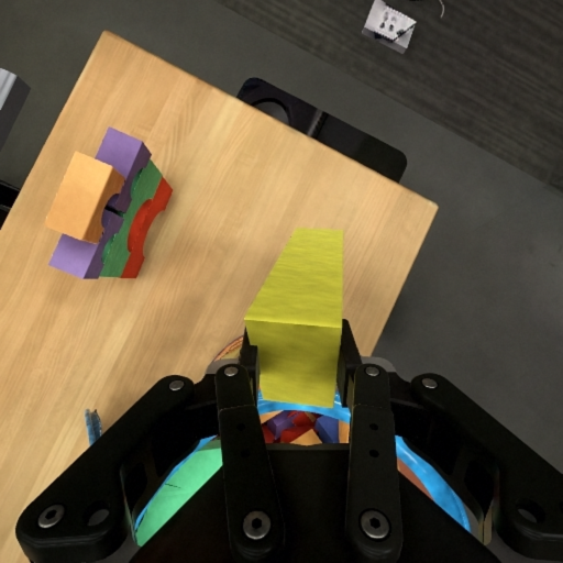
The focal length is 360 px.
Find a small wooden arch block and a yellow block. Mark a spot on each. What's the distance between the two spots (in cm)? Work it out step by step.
Small wooden arch block: pixel (89, 198), depth: about 32.8 cm
Yellow block: pixel (290, 350), depth: about 14.7 cm
Difference across the image: about 20.9 cm
Depth difference = 32.8 - 14.7 = 18.1 cm
Straight-line distance = sqrt(difference across the image^2 + depth difference^2) = sqrt(20.9^2 + 18.1^2) = 27.6 cm
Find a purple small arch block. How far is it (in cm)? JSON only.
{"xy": [114, 141], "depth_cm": 36.6}
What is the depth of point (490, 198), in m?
1.675
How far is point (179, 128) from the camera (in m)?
0.554
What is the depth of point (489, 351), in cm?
167.6
